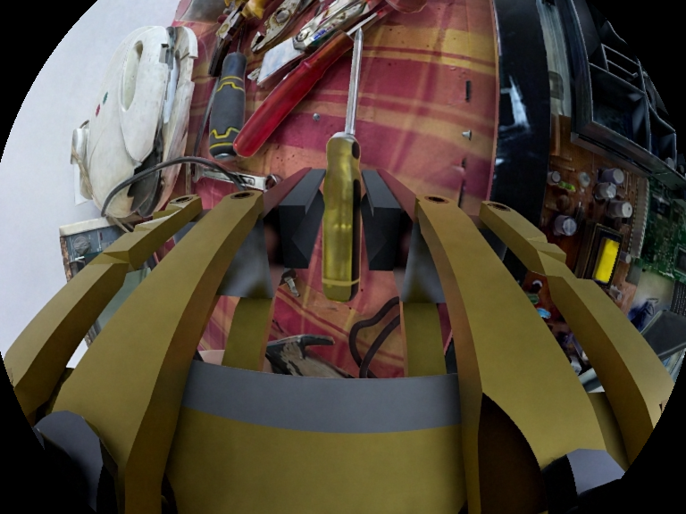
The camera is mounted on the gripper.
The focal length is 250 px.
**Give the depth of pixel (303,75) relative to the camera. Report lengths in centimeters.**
13.8 cm

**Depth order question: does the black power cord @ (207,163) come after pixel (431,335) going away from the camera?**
Yes

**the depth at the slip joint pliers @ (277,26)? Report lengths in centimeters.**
14.9 cm

